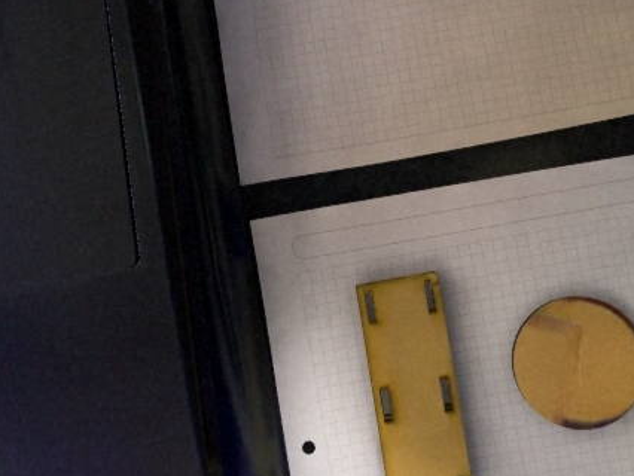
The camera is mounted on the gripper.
The spot at pixel column 356, row 106 and the round wooden disc at pixel column 578, row 339: distance? In centimeters, please.
Answer: 14.2
distance camera the round wooden disc at pixel column 578, row 339
In centimeters, please.
Answer: 12.3
How far into the scene is the laptop stand at pixel column 219, row 211, counting from the camera? In centimeters, please.
Answer: 16.0
which one is more distant the spot at pixel column 564, row 316 or the spot at pixel column 356, row 106
Answer: spot at pixel column 356, row 106
Which is further into the scene, the spot at pixel column 575, row 280 or the spot at pixel column 18, row 249?
Answer: spot at pixel column 18, row 249
Guess how far the spot at pixel column 270, row 417 is from the lens. In centimeters, please.
Answer: 15.0
Estimate the distance that separates the laptop stand at pixel column 219, row 211 and the spot at pixel column 18, row 249. In centimeters, please.
Answer: 6.8
distance camera the spot at pixel column 46, row 256
In centimeters, please.
Answer: 15.5
